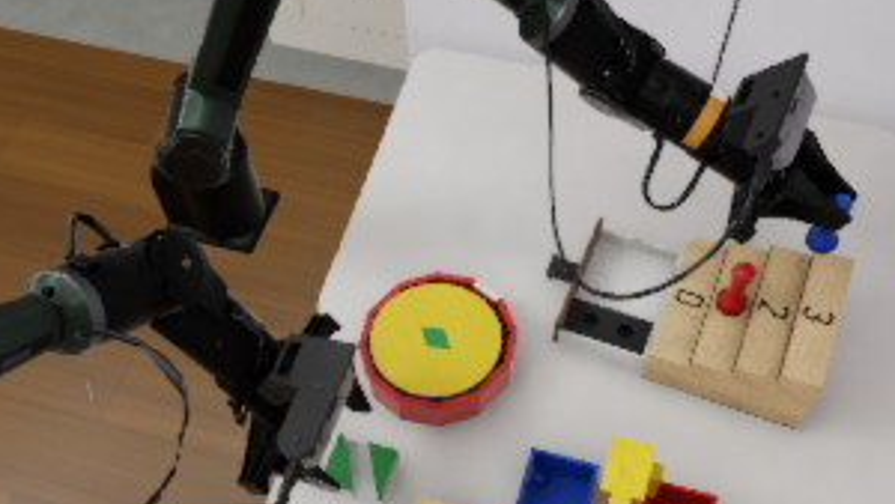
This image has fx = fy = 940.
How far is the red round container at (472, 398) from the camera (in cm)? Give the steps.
Physical size ≈ 15.2 cm
Opposite edges: (364, 370), (515, 327)
Size in the image = √((515 − 364)² + (370 − 327)²) = 157 px
Distance = focal length × physical size / size in the image = 940 × 15.2 / 157 = 91.0 cm
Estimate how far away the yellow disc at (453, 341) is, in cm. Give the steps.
Physical size ≈ 12.5 cm
Opposite edges: (370, 341), (501, 341)
Size in the image = 501 − 370 = 131 px
Distance = focal length × physical size / size in the image = 940 × 12.5 / 131 = 89.7 cm
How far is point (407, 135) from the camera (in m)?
1.073
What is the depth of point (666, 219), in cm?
101.4
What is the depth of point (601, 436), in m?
0.893
